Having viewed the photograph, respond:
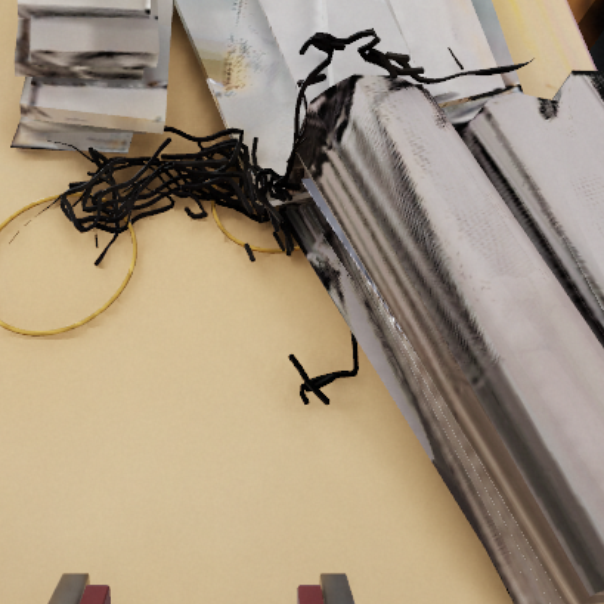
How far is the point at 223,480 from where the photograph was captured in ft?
0.662

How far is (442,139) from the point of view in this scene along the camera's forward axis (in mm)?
192

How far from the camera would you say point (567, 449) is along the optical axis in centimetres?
17.4

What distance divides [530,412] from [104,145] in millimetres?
151

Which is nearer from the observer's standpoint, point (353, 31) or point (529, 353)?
point (529, 353)

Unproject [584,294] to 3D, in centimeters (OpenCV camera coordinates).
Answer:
(7.0, -0.2, 19.5)

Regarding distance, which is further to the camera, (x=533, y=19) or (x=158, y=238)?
(x=533, y=19)

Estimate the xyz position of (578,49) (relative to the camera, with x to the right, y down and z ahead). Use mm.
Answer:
(111, -102, 305)

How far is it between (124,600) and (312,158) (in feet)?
0.392

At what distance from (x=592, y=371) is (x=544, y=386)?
0.045 ft

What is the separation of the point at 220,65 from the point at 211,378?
0.361 feet

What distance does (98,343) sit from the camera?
21.2 cm

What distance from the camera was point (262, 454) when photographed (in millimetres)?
207

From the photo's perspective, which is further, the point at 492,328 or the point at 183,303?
the point at 183,303

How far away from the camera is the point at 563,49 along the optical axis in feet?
0.994

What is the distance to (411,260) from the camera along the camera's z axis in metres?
0.186

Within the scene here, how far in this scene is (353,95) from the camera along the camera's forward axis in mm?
189

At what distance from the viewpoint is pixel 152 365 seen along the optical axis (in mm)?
212

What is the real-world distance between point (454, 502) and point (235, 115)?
0.133 meters

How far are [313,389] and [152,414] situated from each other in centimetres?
4.4

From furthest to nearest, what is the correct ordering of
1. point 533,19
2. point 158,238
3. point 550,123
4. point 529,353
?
point 533,19
point 158,238
point 550,123
point 529,353

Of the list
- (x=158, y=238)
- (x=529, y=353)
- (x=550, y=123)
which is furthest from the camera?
(x=158, y=238)

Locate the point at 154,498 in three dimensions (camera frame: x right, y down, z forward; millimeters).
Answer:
(-38, 49, 197)
